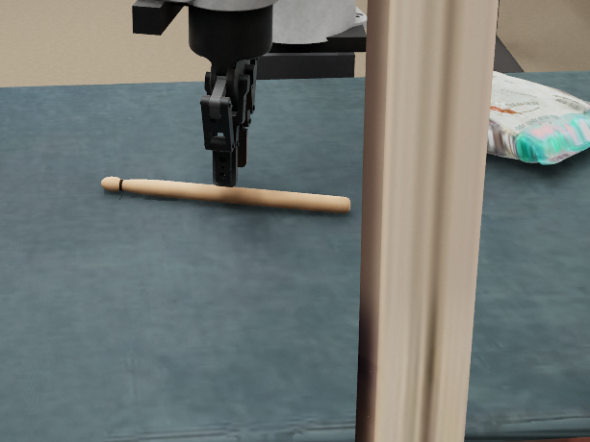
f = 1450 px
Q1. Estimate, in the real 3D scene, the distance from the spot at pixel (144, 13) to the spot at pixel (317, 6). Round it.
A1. Somewhere around 51 cm.

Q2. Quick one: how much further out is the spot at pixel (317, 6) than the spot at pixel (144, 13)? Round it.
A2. Roughly 48 cm.

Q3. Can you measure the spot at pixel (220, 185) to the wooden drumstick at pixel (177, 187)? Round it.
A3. About 5 cm apart.

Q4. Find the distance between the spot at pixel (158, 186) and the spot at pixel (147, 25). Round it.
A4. I'd say 18 cm.

